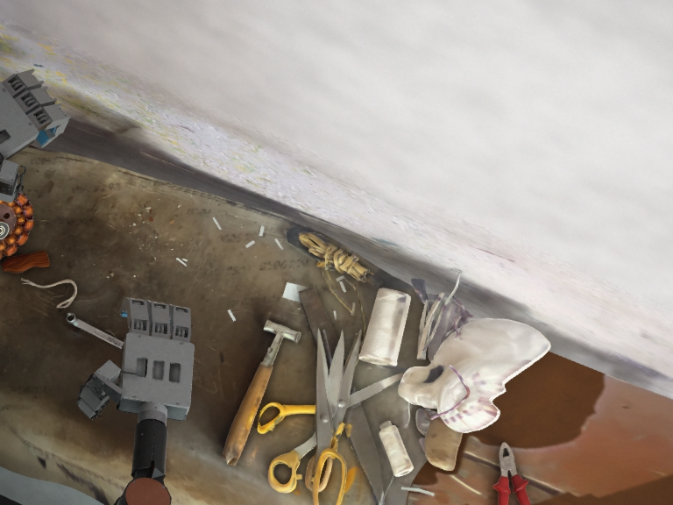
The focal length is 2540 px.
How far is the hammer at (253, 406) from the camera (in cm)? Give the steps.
Actual size ≈ 23.0 cm
Endpoints: (231, 465), (284, 326)
Size in pixels = √((284 − 231)² + (465 − 326)²) = 149 px
Depth = focal length × actual size / size in pixels = 2540 × 23.0 / 149 = 392.1 cm
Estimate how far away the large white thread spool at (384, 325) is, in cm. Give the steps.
Actual size ≈ 12.0 cm
Endpoints: (376, 363), (393, 289)
Size in pixels = √((393 − 376)² + (363 − 289)²) = 76 px
Depth = focal length × actual size / size in pixels = 2540 × 12.0 / 76 = 401.1 cm
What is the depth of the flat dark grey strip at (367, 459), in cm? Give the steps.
Actual size ≈ 15.2 cm
Endpoints: (349, 406), (382, 500)
Size in pixels = √((382 − 349)² + (500 − 406)²) = 100 px
Depth = focal length × actual size / size in pixels = 2540 × 15.2 / 100 = 386.1 cm
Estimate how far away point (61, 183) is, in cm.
395.3
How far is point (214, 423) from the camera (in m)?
3.863
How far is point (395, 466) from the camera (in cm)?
382.3
